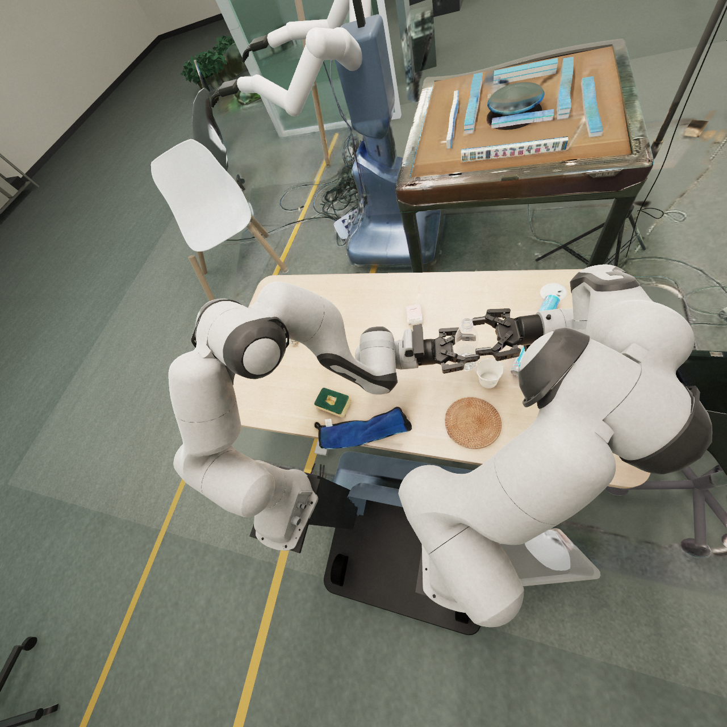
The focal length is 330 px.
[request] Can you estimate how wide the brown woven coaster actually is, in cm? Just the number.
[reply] 15.7
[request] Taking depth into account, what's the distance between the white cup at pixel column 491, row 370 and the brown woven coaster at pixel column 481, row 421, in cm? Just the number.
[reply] 16.2
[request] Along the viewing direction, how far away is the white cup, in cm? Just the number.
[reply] 101.3
